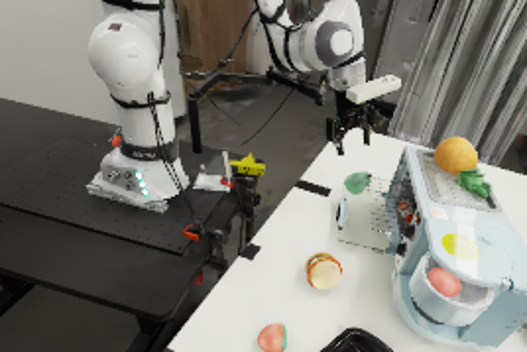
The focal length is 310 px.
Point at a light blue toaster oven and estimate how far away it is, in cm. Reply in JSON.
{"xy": [506, 270], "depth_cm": 50.0}
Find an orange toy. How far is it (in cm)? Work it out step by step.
Location: (461, 162)
Opposite edges: (441, 141), (492, 192)
Span in the image = √((492 - 441)² + (192 - 141)²) = 72 px
Actual span ≈ 16.3 cm
Distance = focal length · actual span / span in the image = 310 · 16.3 / 72 = 70.2 cm
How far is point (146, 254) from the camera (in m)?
0.68
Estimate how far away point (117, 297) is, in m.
0.59
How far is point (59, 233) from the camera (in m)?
0.70
